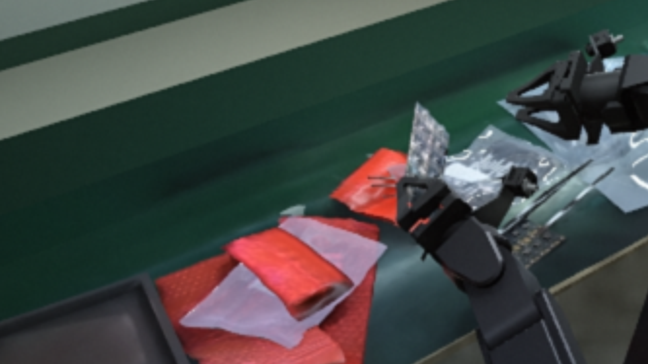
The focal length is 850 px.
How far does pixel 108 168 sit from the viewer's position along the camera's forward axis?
4.483 ft

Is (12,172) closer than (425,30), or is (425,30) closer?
(12,172)

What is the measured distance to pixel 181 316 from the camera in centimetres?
105.6

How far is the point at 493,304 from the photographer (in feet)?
2.622

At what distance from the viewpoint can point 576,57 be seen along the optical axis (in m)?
0.977

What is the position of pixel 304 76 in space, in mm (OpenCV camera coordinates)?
(-36, -196, 1593)

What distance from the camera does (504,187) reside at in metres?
0.897

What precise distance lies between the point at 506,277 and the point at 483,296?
0.029 m

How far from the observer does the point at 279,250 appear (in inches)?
42.92

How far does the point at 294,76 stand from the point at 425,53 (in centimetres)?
26.0

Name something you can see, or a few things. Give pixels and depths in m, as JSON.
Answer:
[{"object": "large red sheet", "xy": [246, 361], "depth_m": 0.932}, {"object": "crumpled red sheet", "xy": [362, 201], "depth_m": 1.200}]

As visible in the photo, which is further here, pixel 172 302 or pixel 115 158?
pixel 115 158

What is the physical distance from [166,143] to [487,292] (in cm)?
75.7

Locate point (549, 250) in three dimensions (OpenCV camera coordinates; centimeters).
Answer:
(29.7, 9.0, 110.8)

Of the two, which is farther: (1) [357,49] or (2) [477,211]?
(1) [357,49]

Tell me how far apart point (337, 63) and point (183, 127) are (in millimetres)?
341

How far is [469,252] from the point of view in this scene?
0.841 m

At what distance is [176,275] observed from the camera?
1.125 m
